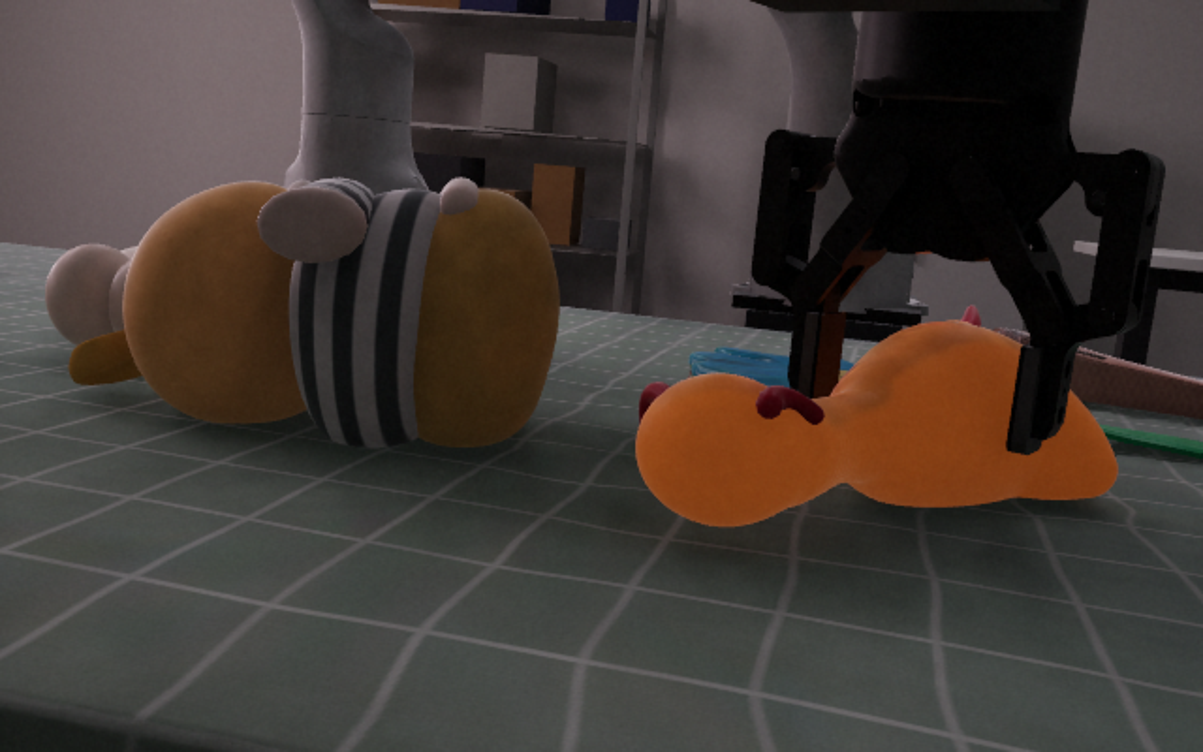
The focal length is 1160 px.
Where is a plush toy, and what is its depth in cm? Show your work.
Position in the image: (455, 292)
Opposite edges: (122, 312), (559, 312)
Apparent size = 559 - 122 = 437 px
True size ~ 15.9 cm
Depth = focal length * true size / apparent size = 1160 * 15.9 / 437 = 42.2 cm
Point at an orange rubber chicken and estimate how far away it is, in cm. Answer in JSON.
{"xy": [765, 459], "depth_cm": 32.9}
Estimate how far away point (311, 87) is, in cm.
116.1
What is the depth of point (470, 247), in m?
0.410
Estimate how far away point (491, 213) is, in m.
0.420
